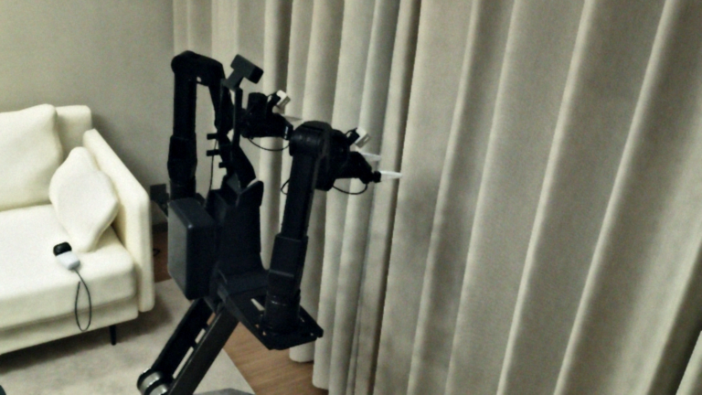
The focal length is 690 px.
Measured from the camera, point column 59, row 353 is 2.82 meters away.
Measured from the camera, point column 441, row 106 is 1.89 meters away.
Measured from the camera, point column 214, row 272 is 1.76 meters away.
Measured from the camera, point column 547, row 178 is 1.49 meters away.
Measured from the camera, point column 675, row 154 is 1.35 meters away.
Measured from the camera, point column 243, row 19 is 2.76 meters away.
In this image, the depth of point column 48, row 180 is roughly 2.96 meters.
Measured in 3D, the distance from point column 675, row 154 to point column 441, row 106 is 0.68 meters.
